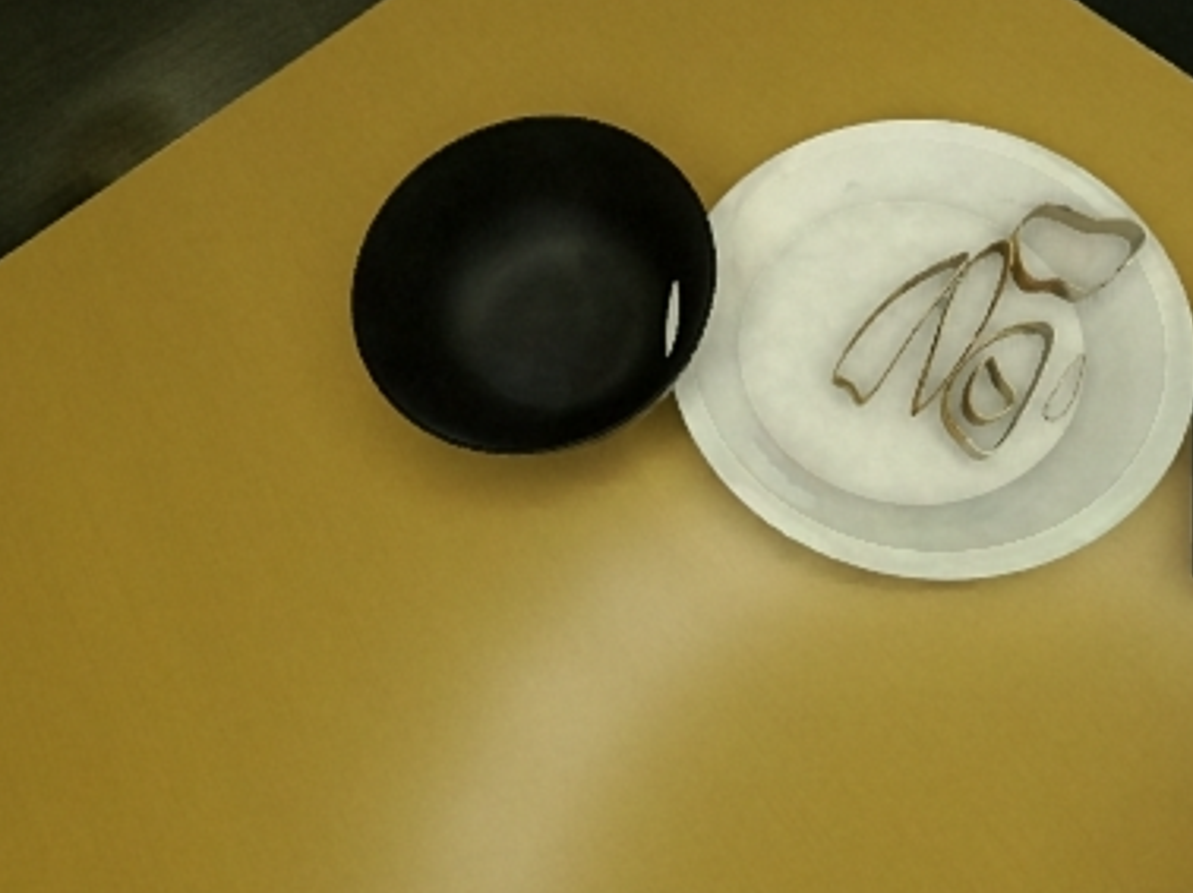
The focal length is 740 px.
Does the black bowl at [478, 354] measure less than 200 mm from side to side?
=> yes
